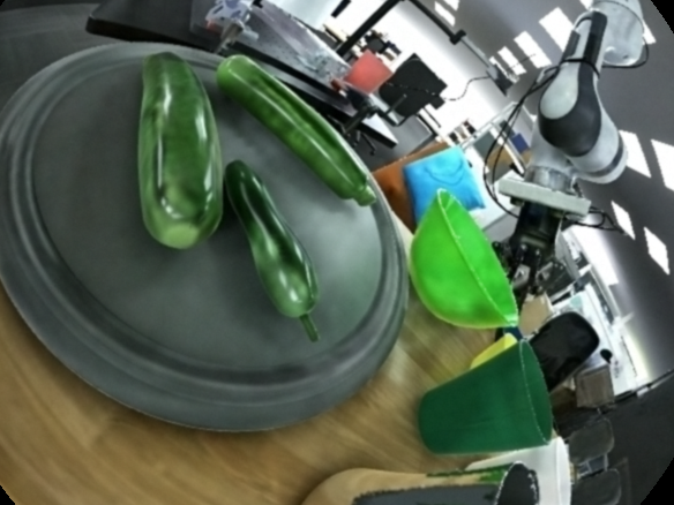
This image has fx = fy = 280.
Is pixel (441, 238) out past 4 inches from the camera?
1) Yes
2) No
Answer:
1) Yes
Please tell me the depth of the green vegetable @ (290, 265) as seen from the camera.
1) 2.7 inches
2) 5.0 inches
3) 1.5 inches
4) 9.4 inches
Answer:
2) 5.0 inches
Which of the two, pixel (58, 274) or the bright green bowl @ (481, 295), is further from the camera?
1) pixel (58, 274)
2) the bright green bowl @ (481, 295)
Answer:
2) the bright green bowl @ (481, 295)
